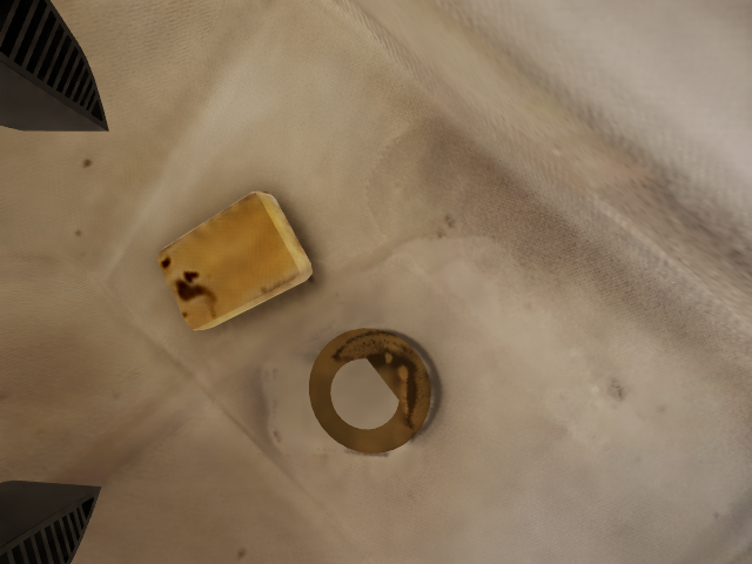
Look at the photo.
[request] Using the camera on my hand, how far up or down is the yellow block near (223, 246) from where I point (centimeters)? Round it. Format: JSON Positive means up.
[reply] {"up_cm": 3}
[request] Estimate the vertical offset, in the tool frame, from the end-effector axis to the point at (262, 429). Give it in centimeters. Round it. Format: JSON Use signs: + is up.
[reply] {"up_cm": -7}
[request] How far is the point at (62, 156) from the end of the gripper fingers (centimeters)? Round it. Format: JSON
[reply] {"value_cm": 22}
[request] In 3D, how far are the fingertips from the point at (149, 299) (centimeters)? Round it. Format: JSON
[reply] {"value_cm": 24}
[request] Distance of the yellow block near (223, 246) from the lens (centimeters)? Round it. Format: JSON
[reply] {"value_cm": 36}
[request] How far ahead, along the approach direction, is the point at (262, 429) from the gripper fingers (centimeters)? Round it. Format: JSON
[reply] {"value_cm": 22}
